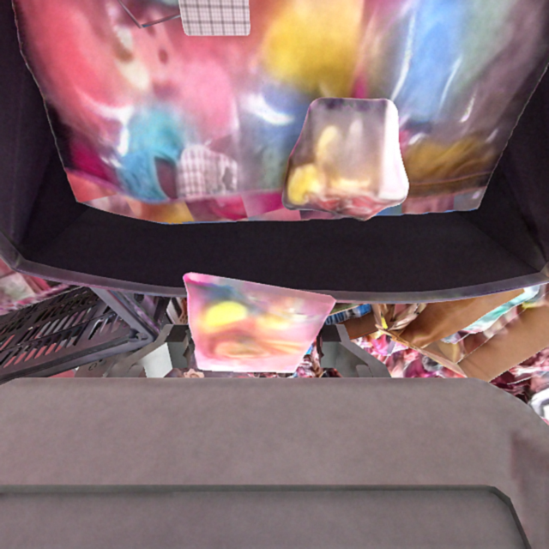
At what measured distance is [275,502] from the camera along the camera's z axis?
0.072 meters

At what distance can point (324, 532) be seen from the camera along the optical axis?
66mm

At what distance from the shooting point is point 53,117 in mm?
213

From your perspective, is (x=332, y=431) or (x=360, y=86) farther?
(x=360, y=86)

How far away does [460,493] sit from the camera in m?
0.073

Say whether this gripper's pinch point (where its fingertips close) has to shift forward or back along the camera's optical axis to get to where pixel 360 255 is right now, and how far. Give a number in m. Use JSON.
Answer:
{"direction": "forward", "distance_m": 0.096}

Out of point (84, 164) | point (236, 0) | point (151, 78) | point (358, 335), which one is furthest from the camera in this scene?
point (358, 335)

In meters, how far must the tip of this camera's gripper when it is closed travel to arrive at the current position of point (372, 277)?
0.122

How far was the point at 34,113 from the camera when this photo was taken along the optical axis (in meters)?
0.213

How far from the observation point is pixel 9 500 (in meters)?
0.072

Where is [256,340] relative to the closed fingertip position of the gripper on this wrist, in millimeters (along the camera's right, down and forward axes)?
(1, 4, -3)

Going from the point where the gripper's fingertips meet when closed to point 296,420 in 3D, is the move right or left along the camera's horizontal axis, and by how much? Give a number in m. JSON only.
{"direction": "right", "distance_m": 0.018}

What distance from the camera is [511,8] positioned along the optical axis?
188 millimetres

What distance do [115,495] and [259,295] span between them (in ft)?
0.260

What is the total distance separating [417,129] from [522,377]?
2.678ft

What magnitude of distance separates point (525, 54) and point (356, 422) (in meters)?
0.286

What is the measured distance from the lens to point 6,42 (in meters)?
0.189

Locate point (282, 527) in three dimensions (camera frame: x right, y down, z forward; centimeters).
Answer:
(0.2, 6.2, 6.7)

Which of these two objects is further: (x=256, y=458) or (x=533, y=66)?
(x=533, y=66)

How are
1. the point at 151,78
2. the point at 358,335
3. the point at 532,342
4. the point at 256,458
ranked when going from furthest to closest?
the point at 358,335, the point at 532,342, the point at 151,78, the point at 256,458

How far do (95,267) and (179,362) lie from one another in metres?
0.127

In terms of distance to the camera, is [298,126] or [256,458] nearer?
[256,458]

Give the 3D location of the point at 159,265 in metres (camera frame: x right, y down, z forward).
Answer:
(-0.096, -0.008, 0.229)

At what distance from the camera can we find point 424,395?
9.7 centimetres

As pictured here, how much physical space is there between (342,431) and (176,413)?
55 millimetres

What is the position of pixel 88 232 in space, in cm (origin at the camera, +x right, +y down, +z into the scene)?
(-16.9, -3.9, 24.7)

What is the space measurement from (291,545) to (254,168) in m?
0.231
